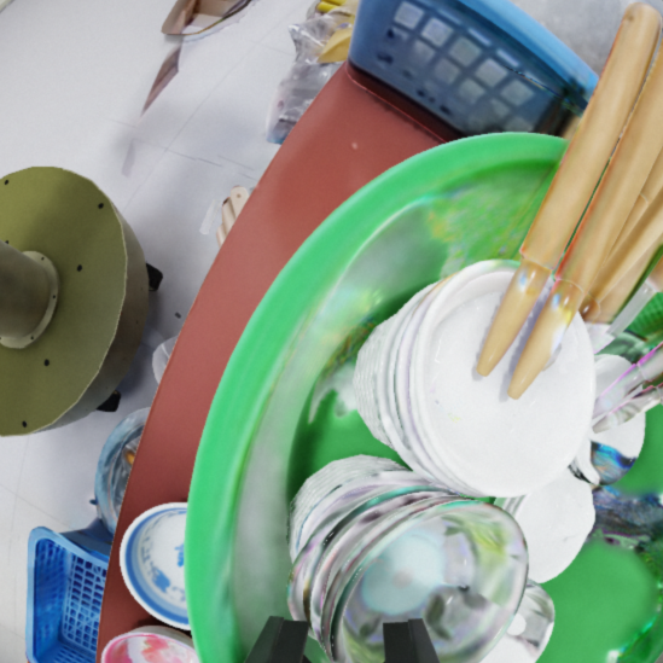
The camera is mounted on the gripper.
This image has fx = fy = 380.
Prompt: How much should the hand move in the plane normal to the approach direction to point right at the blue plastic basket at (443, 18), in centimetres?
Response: 5.4 cm to the right, 30.1 cm up

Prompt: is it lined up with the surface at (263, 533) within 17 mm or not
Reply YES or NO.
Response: NO

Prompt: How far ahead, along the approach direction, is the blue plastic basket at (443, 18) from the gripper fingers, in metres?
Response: 0.062 m

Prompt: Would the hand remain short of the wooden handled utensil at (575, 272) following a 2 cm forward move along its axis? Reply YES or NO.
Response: YES

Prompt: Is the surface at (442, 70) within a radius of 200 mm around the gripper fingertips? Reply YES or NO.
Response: NO

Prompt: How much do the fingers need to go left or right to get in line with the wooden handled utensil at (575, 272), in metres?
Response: 0.087 m to the right

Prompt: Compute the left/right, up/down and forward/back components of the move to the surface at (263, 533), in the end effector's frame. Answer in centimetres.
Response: 3.3 cm to the left, 2.3 cm up, 3.9 cm forward

